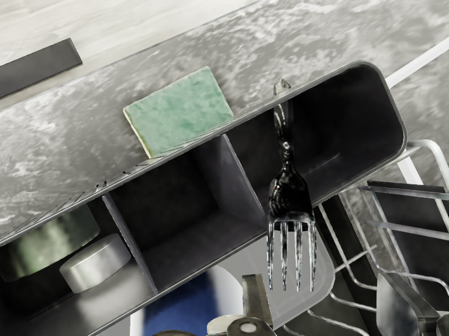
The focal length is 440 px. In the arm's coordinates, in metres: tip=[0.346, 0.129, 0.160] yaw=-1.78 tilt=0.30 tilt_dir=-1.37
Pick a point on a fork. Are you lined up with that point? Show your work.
Fork: at (284, 189)
Spot straight below the gripper: (195, 220)
Offset right in the image ≈ 0.020 m
Offset up in the image ≈ 0.035 m
Image right, in the arm's axes = (cos(yaw), sin(yaw)) = (cos(-1.78), sin(-1.78)) = (-0.208, -0.978)
Image up, in the arm's axes = (-sin(yaw), cos(yaw)) = (0.978, -0.208)
Move = offset right × image right + offset up × image up = 0.020 × (-0.208, -0.978) + 0.035 × (0.978, -0.208) = (0.030, -0.027) m
Goal = tip + move = (0.346, 0.129) + (0.030, -0.027) = (0.376, 0.102) m
Length of the move = √(0.030² + (-0.027)²) = 0.040 m
Lined up (within 0.02 m)? 0.040 ≥ 0.02, so no
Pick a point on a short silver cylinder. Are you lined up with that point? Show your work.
Short silver cylinder: at (111, 254)
Spot straight below the gripper: (195, 220)
Offset right in the image ≈ -0.071 m
Offset up in the image ≈ -0.005 m
Image right, in the arm's axes = (cos(yaw), sin(yaw)) = (cos(-1.78), sin(-1.78)) = (-0.208, -0.978)
Image up, in the arm's axes = (-sin(yaw), cos(yaw)) = (0.978, -0.208)
Move = offset right × image right + offset up × image up = -0.071 × (-0.208, -0.978) + (-0.005) × (0.978, -0.208) = (0.010, 0.070) m
Goal = tip + move = (0.346, 0.129) + (0.010, 0.070) = (0.356, 0.199) m
Length of the move = √(0.010² + 0.070²) = 0.071 m
Lined up (within 0.02 m)? 0.071 ≥ 0.02, so no
